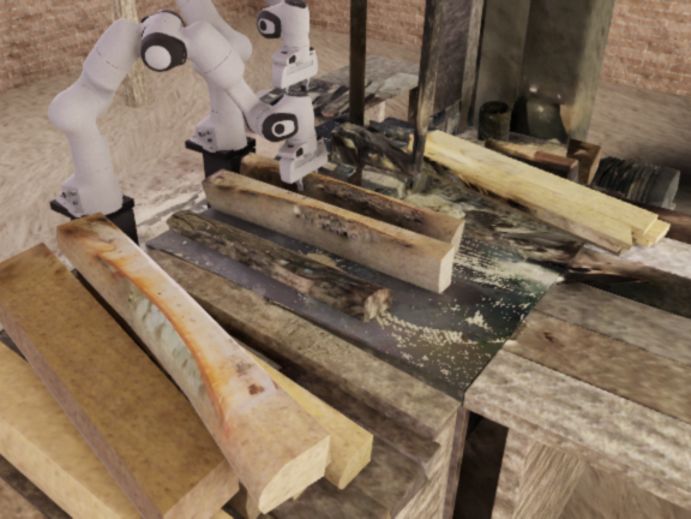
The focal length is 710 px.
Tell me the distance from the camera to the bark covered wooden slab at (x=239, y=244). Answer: Depth: 1.96 m.
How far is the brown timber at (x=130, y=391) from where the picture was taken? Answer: 1.31 m, roughly.
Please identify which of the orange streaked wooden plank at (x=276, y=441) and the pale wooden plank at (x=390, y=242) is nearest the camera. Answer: Should be the orange streaked wooden plank.
